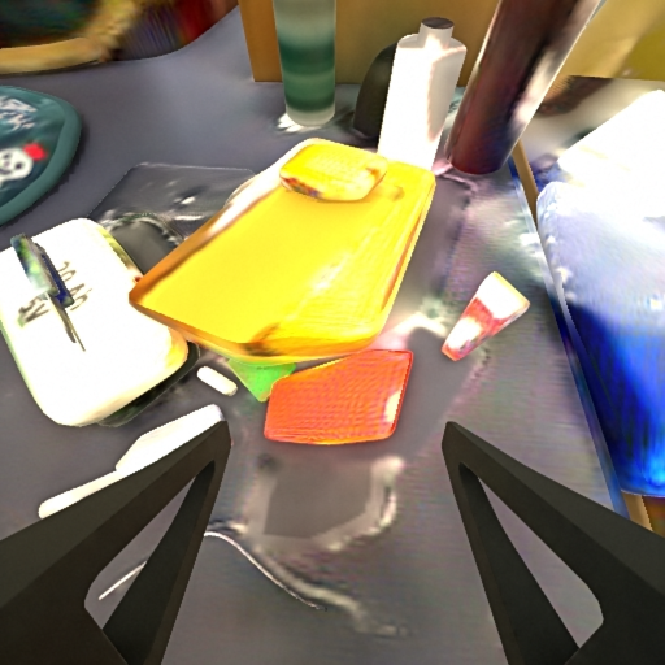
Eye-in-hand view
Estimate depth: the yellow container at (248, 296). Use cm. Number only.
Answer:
15.2
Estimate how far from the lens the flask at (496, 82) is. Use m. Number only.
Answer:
0.201
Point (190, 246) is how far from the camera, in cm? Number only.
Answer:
16.9
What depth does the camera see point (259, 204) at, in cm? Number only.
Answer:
18.6
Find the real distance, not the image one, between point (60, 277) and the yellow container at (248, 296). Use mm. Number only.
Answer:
131
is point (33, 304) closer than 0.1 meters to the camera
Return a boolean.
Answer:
False
